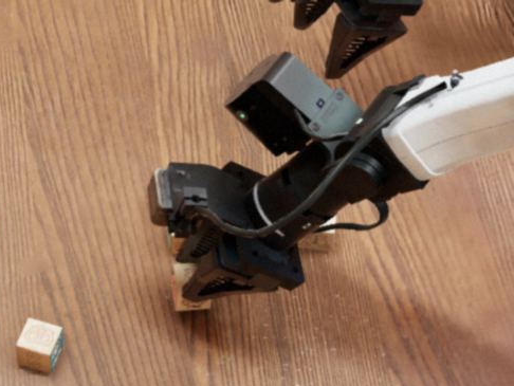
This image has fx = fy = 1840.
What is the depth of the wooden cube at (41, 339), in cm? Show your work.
Physical size ≈ 4.0 cm
Opposite edges: (33, 367), (46, 322)
Apparent size = √((46 − 33)² + (367 − 322)²) = 47 px
Distance = focal length × physical size / apparent size = 1840 × 4.0 / 47 = 156.6 cm
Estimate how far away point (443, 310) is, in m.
1.57
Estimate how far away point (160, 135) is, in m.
1.68
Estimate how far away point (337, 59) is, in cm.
157.5
